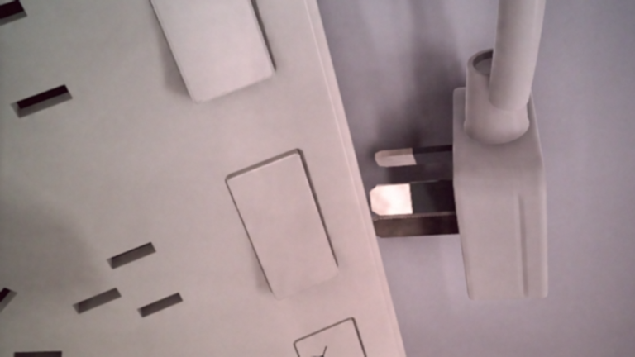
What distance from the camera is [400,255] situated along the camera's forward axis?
0.541 feet

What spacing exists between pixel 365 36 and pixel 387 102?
1.7 cm

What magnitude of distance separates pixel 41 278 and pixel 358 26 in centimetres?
7.6

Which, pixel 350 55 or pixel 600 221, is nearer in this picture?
pixel 350 55

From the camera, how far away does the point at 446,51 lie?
0.14 meters

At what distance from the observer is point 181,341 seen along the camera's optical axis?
12.0 centimetres

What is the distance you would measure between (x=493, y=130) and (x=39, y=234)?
80 mm

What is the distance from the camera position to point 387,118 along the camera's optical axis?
14.1 cm

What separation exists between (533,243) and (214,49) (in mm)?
69

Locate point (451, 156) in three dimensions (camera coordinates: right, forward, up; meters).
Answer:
(0.029, 0.137, 0.005)

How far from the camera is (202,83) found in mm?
91

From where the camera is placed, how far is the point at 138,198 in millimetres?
101

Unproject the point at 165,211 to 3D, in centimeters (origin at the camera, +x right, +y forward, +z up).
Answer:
(-2.5, 10.4, -0.5)

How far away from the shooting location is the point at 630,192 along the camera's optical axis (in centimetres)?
17.7

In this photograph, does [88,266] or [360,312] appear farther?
[360,312]

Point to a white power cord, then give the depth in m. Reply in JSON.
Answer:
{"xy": [514, 79], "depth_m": 0.105}

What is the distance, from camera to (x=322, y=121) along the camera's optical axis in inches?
4.09

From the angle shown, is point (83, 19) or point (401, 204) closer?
point (83, 19)
